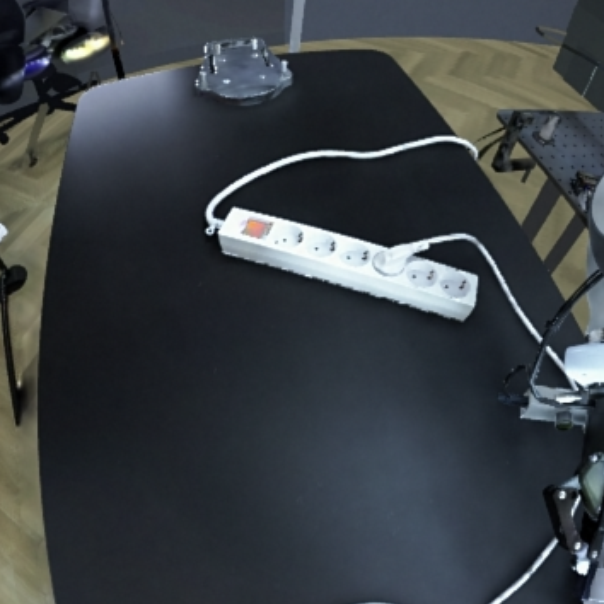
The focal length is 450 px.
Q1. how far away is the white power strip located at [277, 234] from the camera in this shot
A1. 55.9 centimeters

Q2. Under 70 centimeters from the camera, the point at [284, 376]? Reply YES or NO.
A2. YES

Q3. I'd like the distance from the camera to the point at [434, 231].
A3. 60.6 centimeters

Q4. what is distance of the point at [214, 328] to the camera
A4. 51.4 centimeters

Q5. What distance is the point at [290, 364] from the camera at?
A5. 49.1 centimeters

